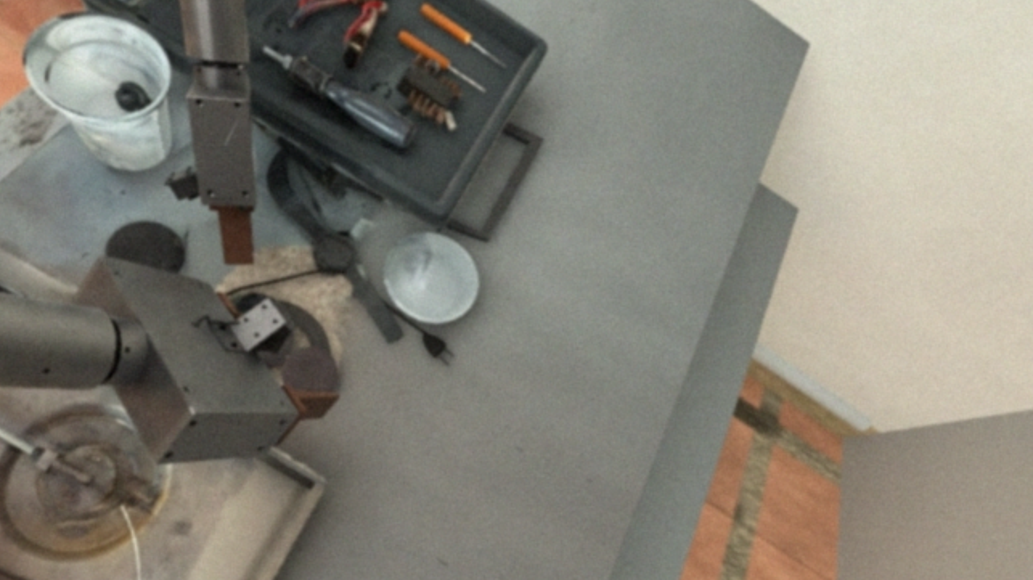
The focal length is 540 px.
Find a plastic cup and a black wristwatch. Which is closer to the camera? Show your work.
Plastic cup: at (110, 68), depth ≈ 55.9 cm
Black wristwatch: at (336, 246), depth ≈ 62.5 cm
Compare the depths: 55.9 < 62.5
Answer: plastic cup
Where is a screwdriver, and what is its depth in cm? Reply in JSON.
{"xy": [397, 126], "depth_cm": 60.3}
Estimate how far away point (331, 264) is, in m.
0.617
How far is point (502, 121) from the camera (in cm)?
65.4
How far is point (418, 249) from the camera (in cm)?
65.7
